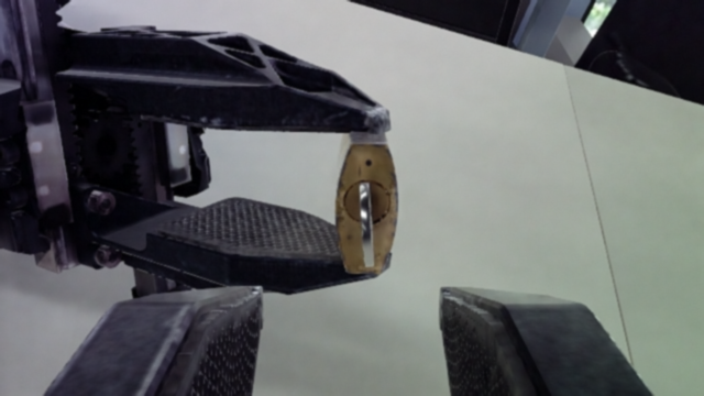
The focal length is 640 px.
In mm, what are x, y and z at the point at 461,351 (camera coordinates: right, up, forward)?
(11, -16, 66)

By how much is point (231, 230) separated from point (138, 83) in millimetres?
36

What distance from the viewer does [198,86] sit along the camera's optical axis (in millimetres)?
119

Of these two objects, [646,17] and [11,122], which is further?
[646,17]

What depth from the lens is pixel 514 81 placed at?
54.1cm

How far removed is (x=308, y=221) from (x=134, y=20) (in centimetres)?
38.8

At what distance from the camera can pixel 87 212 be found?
150 mm

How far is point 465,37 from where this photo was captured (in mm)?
585

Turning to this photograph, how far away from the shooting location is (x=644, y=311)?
36.4 cm

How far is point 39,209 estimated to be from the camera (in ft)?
0.464

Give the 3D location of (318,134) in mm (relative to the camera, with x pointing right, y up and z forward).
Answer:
(-22, 42, 419)

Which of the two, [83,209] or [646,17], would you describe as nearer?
[83,209]

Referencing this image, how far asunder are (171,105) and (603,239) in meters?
0.346

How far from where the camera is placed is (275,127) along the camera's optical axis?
0.386 ft

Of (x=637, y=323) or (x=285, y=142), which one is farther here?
(x=285, y=142)

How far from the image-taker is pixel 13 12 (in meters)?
0.135

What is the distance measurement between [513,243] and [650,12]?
1012 millimetres

